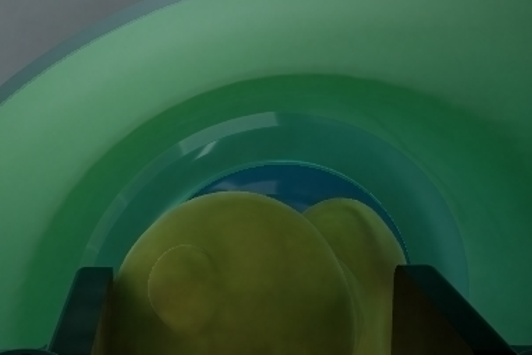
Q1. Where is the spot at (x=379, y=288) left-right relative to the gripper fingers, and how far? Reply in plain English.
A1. Roughly 28 mm right.

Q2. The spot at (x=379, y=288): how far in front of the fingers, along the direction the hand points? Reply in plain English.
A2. 25 mm more.

